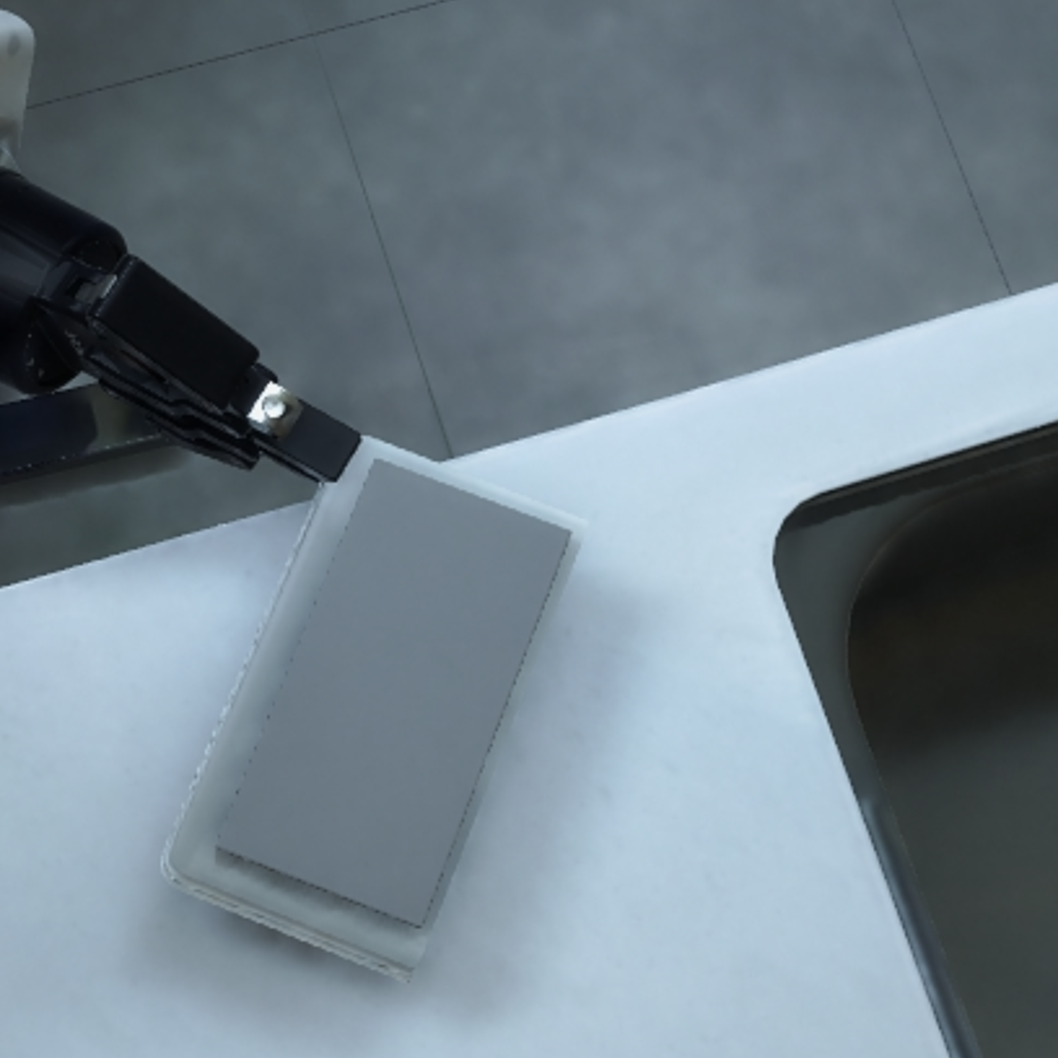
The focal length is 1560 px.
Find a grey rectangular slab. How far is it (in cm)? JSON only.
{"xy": [359, 683], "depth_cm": 55.1}
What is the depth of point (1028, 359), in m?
0.650
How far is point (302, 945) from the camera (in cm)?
58.9
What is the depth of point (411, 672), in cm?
55.2
